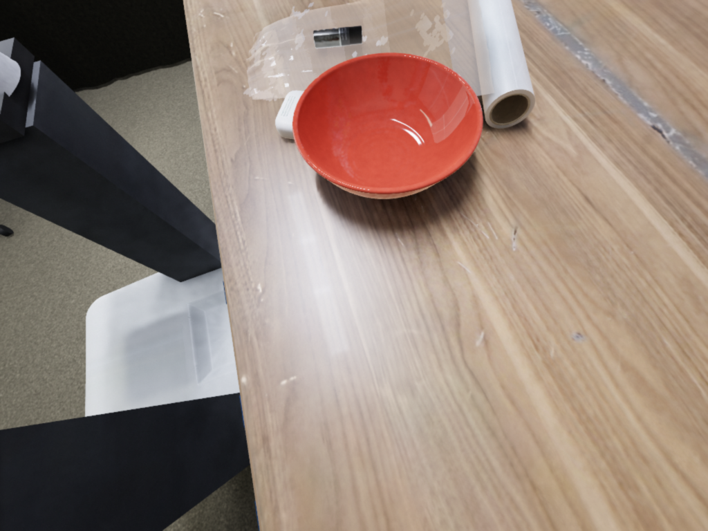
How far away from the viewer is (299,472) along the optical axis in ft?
0.636

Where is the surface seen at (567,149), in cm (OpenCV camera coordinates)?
(21.9, -11.9, 28.0)

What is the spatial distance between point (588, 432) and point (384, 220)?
22.3 cm

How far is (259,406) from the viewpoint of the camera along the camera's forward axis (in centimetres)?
21.1

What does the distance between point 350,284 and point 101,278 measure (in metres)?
1.500

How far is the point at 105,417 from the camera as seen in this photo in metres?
0.305

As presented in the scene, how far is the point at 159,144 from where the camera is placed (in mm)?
1502

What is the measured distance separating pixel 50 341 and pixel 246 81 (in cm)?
147.8

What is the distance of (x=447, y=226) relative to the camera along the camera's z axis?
0.257 metres

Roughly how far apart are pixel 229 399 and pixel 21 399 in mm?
1168

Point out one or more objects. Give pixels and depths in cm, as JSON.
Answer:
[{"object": "small black cylinder", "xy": [355, 36], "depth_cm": 34.5}, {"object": "cling film roll", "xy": [508, 99], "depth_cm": 29.7}, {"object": "red dish", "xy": [366, 104], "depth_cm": 29.2}]

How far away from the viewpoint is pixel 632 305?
0.220 metres

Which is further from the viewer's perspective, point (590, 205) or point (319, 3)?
point (319, 3)

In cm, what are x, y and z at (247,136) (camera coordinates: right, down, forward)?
(-12.3, -14.9, 31.5)

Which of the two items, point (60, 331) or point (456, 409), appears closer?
point (456, 409)

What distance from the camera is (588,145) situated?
0.280 m

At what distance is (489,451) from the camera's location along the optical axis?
0.191m

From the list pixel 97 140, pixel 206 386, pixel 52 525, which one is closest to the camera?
pixel 52 525
